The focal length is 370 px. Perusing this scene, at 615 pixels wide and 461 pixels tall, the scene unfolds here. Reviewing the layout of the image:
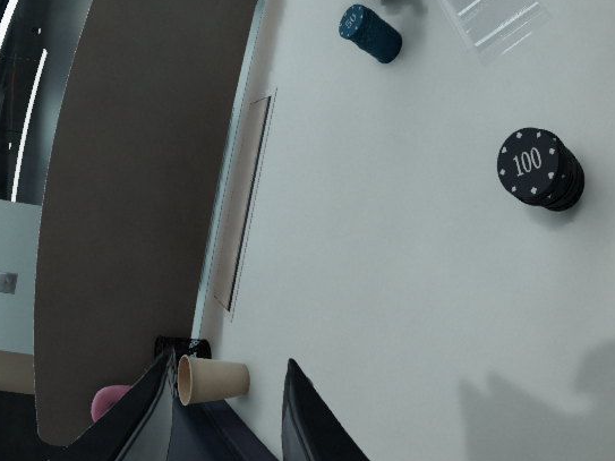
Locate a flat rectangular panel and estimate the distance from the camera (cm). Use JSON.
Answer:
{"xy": [223, 281], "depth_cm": 64.8}

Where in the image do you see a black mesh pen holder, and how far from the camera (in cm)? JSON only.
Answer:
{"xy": [206, 353], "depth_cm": 65.1}

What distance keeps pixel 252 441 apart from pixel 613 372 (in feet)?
1.442

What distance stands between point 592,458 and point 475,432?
0.298ft

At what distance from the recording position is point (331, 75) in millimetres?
442

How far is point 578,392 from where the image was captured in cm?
16.6

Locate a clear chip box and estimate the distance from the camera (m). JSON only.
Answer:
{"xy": [481, 24], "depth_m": 0.248}

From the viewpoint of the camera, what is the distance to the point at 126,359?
2.105ft

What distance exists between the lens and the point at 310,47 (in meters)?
0.495

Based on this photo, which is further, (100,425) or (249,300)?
(249,300)

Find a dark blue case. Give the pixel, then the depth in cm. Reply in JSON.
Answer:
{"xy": [242, 447], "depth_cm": 42.4}

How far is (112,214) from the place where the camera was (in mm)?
594

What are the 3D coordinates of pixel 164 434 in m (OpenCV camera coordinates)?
(-0.036, 0.054, 0.082)

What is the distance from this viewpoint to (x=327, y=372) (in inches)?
14.56

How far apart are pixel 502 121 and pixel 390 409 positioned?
247mm

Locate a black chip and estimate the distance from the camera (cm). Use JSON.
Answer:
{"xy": [529, 171], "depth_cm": 17.0}

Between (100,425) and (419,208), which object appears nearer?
(100,425)

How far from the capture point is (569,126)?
195 millimetres

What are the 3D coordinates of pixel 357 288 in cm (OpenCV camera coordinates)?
(4.9, 5.6, 35.5)

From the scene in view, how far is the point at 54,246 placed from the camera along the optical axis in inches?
21.36

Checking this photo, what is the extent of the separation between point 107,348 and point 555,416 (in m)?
0.710

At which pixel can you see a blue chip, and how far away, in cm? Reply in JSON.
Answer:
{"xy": [351, 24], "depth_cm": 31.5}

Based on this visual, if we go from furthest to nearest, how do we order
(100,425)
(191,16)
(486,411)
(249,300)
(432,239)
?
(191,16)
(249,300)
(432,239)
(486,411)
(100,425)
